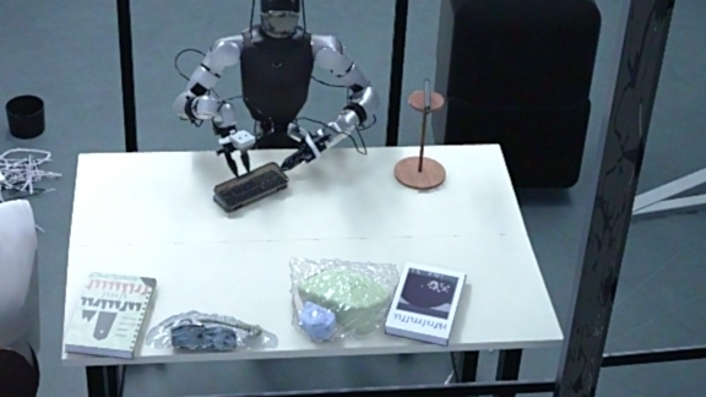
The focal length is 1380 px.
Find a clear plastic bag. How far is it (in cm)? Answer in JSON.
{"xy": [243, 335], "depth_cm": 324.2}
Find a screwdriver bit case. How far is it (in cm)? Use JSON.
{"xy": [227, 200], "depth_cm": 367.1}
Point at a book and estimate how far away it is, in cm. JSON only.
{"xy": [434, 316], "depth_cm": 333.6}
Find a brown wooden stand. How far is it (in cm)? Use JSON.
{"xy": [428, 178], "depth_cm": 381.0}
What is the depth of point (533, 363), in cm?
433.7
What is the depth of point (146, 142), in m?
5.257
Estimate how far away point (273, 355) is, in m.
3.278
